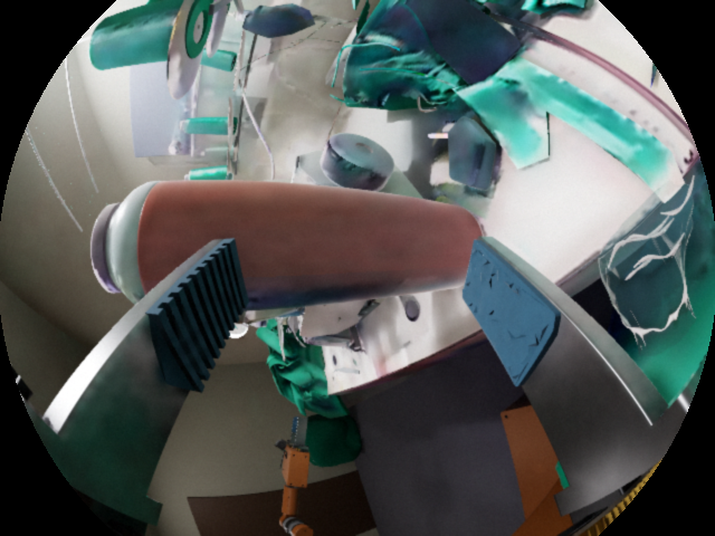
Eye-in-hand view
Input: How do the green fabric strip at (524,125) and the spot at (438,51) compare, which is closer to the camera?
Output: It's the green fabric strip at (524,125).
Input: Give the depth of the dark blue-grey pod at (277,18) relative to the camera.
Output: The camera is 23.0 cm from the dark blue-grey pod at (277,18).
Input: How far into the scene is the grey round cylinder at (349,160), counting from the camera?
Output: It's about 21.2 cm away.
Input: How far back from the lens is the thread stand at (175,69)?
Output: Roughly 11.5 cm from the viewpoint.
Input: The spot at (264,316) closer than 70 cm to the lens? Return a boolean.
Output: true
